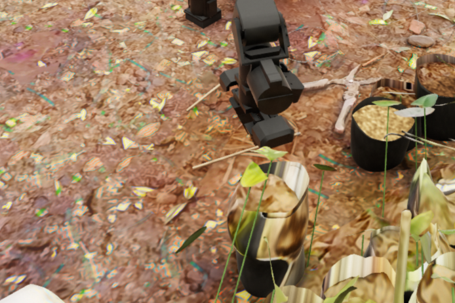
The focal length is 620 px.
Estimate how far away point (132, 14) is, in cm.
149.2
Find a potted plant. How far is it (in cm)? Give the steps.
Pixel: (284, 211)
Endpoints: (228, 232), (303, 244)
Span in the image = √((303 − 228)² + (244 − 232)²) = 76 px
Physical span ≈ 10.6 cm
Distance = focal length × physical span / span in the image = 620 × 10.6 / 76 = 86.5 cm
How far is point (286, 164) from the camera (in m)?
0.930
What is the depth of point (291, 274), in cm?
88.1
